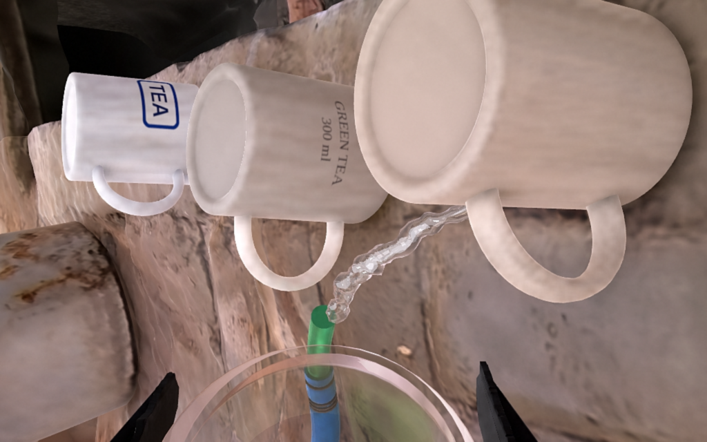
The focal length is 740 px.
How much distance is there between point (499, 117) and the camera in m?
0.221

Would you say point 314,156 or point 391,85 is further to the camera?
point 314,156

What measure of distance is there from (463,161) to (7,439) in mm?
849

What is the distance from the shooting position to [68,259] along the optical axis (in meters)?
0.934

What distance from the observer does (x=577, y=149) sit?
24.5cm

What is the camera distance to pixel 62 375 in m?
0.895

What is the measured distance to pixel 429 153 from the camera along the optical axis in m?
0.249

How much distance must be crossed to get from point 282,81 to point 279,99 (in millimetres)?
17

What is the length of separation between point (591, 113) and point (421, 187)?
6.0cm

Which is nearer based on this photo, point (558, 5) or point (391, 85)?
point (558, 5)

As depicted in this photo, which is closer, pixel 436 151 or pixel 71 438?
pixel 436 151

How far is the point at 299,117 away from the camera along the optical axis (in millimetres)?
384

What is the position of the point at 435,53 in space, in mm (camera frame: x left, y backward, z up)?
(-27, -247, 56)

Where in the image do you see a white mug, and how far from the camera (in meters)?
(531, 108), 0.227 meters

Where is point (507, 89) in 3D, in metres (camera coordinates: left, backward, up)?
(-0.046, -0.220, 0.039)

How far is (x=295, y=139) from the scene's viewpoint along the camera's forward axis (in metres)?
0.381

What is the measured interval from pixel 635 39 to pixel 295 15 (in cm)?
106.2

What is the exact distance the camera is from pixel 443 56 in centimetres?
24.3
